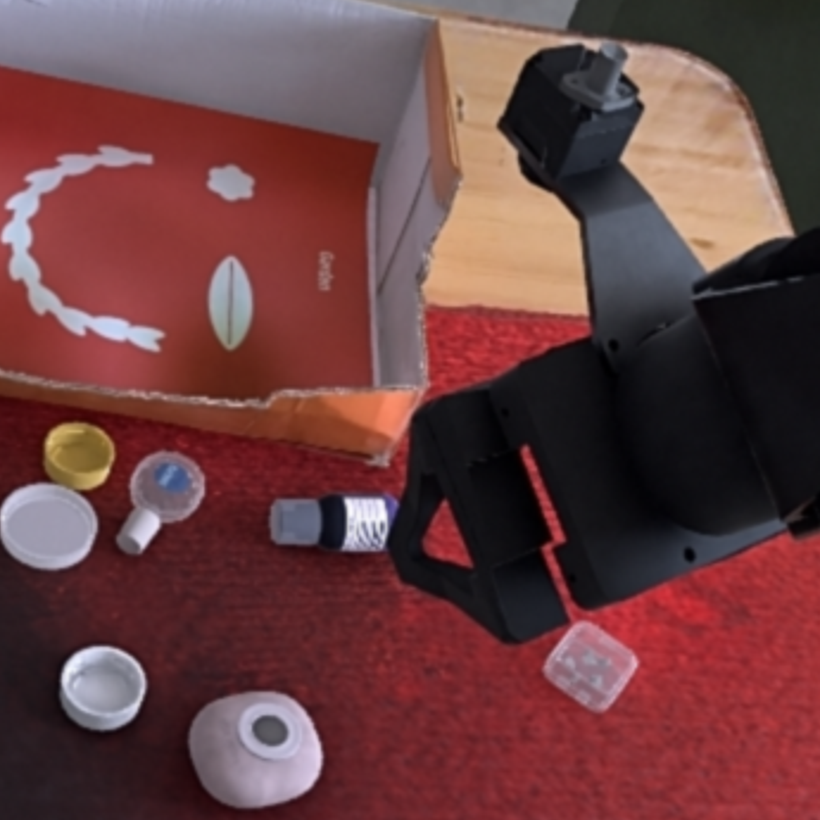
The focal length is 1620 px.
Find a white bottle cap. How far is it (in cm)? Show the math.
Pixel: (105, 704)
Edges: (61, 688), (144, 688)
Size in the image = 144 - 61 = 83 px
Actual size ≈ 3.5 cm
Depth = focal length × actual size / size in the image = 1620 × 3.5 / 83 = 68.3 cm
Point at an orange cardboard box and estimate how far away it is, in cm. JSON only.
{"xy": [215, 15], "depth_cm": 84.7}
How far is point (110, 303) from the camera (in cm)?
82.6
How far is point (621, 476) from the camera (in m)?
0.41
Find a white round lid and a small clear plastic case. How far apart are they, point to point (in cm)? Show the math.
White round lid: at (65, 533), depth ≈ 73.9 cm
Small clear plastic case: at (612, 664), depth ≈ 77.2 cm
Difference across the image ≈ 26.0 cm
Depth difference = 77.2 - 73.9 = 3.3 cm
Total distance = √(difference across the image² + depth difference²) = √(26.0² + 3.3²) = 26.2 cm
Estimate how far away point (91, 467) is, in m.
0.76
